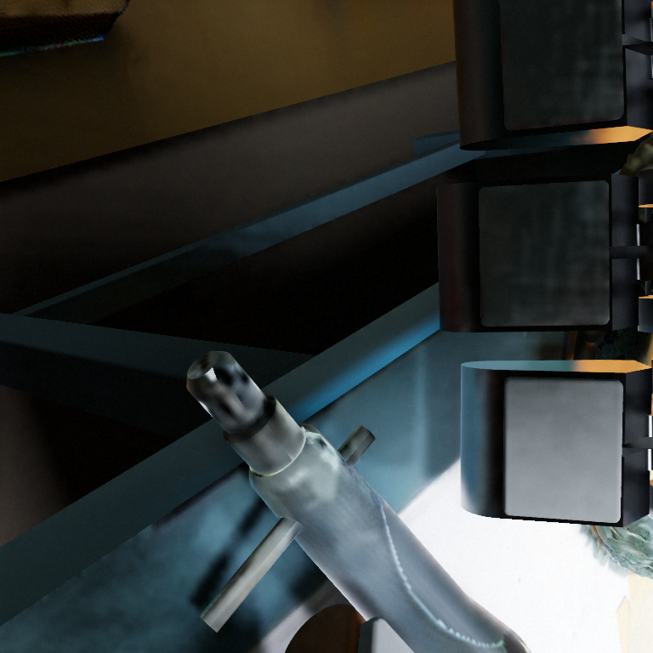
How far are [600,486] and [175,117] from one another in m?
0.438

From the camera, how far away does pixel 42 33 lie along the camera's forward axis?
439 millimetres

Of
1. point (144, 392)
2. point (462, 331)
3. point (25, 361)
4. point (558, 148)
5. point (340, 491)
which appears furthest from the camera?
point (558, 148)

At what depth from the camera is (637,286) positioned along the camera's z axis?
143mm

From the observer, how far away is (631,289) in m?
0.141

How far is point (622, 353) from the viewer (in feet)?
0.621

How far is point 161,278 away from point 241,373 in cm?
38.3

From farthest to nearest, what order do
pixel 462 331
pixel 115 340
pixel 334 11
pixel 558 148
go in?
1. pixel 558 148
2. pixel 334 11
3. pixel 115 340
4. pixel 462 331

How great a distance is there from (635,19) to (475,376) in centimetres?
6.9

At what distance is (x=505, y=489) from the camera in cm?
13.8

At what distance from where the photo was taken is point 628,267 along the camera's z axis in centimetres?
14.0

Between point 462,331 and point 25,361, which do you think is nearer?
point 462,331

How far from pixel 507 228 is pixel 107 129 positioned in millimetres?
393

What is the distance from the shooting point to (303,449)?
0.377ft

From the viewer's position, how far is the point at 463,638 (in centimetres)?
13.8

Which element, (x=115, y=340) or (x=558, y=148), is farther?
(x=558, y=148)

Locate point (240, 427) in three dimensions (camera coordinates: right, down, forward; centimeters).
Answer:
(-1.3, 1.5, 11.0)

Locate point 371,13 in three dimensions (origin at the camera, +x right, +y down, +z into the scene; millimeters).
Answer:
(38, -270, 637)

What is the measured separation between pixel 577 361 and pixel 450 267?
3.5 centimetres

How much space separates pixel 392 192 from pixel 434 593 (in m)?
0.529

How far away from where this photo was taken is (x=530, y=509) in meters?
0.137

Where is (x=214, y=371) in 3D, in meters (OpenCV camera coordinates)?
(-0.016, 0.007, 0.106)

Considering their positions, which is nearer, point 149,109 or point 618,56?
point 618,56
